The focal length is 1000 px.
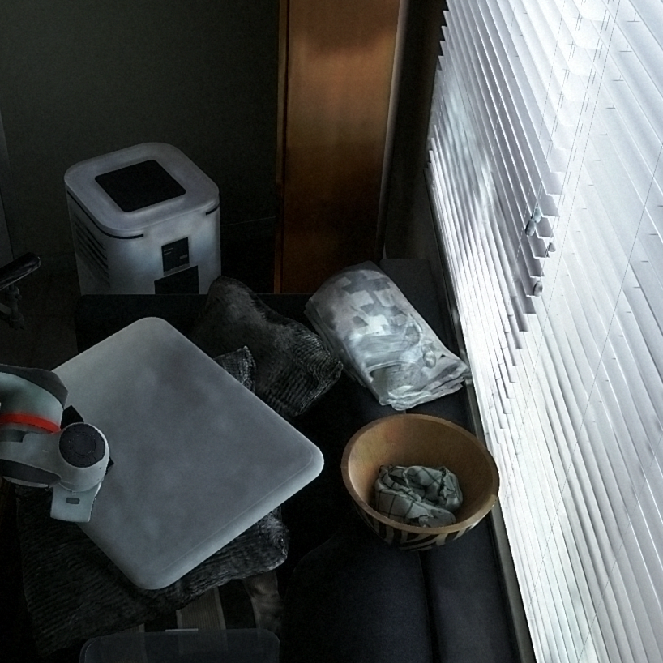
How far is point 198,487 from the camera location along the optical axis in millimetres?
1804

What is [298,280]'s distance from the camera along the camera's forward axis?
128.04 inches

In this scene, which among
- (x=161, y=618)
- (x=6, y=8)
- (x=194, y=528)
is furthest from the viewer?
(x=6, y=8)

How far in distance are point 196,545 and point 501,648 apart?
0.603 metres

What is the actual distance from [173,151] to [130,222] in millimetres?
385

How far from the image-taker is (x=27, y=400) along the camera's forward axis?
1.526 metres

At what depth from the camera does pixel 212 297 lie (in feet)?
8.542

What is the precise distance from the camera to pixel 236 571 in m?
1.944

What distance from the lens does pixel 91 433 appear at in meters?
1.507

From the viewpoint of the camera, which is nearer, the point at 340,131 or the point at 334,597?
the point at 334,597

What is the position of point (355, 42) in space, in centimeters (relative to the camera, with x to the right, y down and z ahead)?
(6.5, -79.3, 277.1)

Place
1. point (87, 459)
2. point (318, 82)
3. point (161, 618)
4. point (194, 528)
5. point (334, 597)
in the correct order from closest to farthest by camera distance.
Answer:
point (87, 459), point (194, 528), point (334, 597), point (161, 618), point (318, 82)

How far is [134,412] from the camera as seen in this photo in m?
1.954

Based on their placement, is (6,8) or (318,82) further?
(6,8)

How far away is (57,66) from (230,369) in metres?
1.586

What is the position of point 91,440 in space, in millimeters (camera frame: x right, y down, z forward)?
(-364, 165, 1503)

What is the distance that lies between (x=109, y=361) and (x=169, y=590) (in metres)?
0.478

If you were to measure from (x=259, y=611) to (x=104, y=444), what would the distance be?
78.0cm

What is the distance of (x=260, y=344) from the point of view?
240.8 centimetres

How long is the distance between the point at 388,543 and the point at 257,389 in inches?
22.06

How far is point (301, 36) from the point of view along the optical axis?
2.704 m

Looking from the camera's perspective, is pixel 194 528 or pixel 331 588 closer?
pixel 194 528

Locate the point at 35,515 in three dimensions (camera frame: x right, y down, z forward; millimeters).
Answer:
(-605, 375, 2019)
